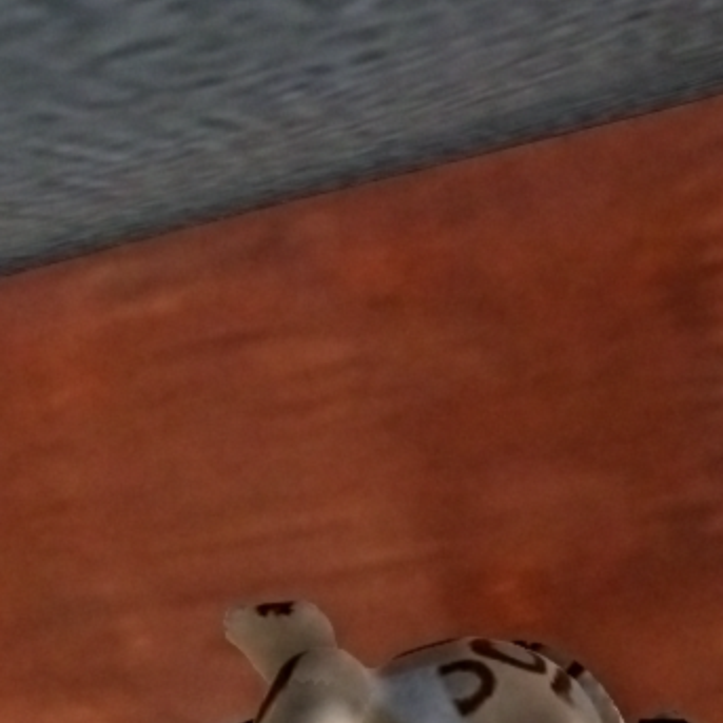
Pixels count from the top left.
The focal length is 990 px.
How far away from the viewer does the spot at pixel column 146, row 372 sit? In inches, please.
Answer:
6.7
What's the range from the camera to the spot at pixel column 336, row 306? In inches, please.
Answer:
6.4
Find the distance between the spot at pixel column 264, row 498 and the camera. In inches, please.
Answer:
6.6
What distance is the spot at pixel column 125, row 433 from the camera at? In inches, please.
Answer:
6.7
